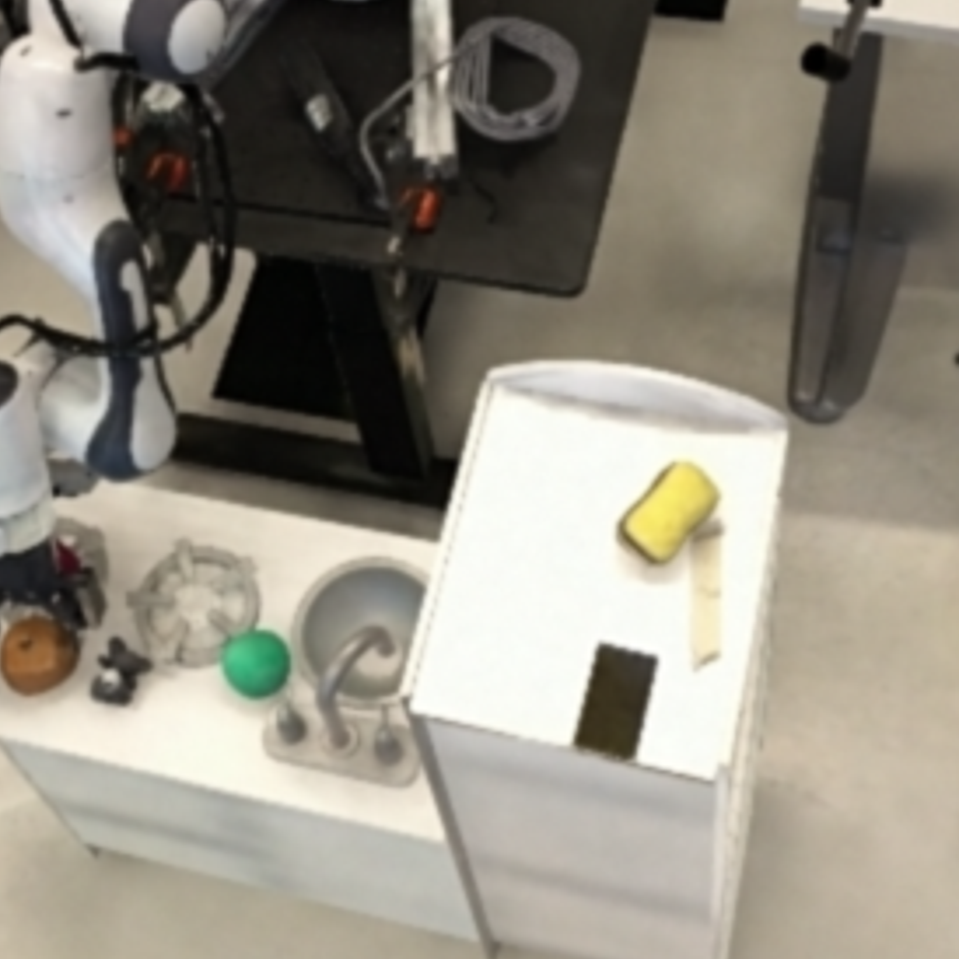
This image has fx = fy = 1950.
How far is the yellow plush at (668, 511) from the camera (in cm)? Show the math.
True span ≈ 8.8 cm
Endpoints: (630, 554), (704, 472)
Span in pixels = √((704 - 630)² + (554 - 472)²) = 110 px
Depth = focal length · true span / span in pixels = 1950 · 8.8 / 110 = 156.0 cm
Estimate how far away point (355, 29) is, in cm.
206.2
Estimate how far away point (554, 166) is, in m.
1.93
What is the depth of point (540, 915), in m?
2.02
